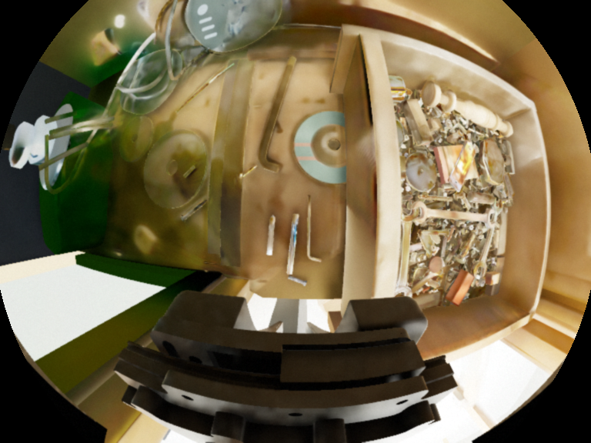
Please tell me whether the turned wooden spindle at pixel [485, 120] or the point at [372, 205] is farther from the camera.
the turned wooden spindle at pixel [485, 120]

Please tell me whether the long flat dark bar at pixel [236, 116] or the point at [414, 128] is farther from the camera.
the long flat dark bar at pixel [236, 116]

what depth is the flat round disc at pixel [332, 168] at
roughly 24.8 cm

